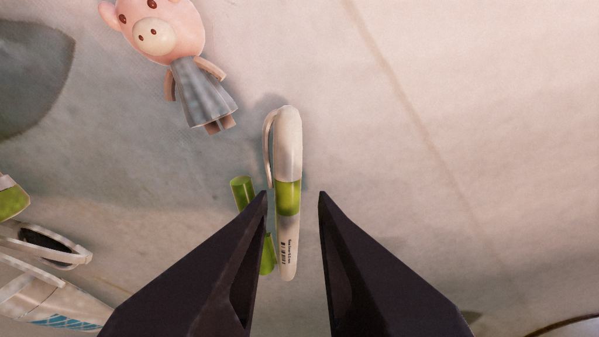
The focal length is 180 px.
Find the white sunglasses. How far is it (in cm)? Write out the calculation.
Position in the image: (61, 255)
Edges: (13, 233), (87, 263)
Span in the image = √((87 − 13)² + (263 − 233)²) = 80 px
Physical span ≈ 5.8 cm
Distance = focal length × physical span / span in the image = 180 × 5.8 / 80 = 13.1 cm
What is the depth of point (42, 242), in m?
0.136
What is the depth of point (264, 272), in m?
0.139
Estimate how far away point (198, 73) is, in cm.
7.8
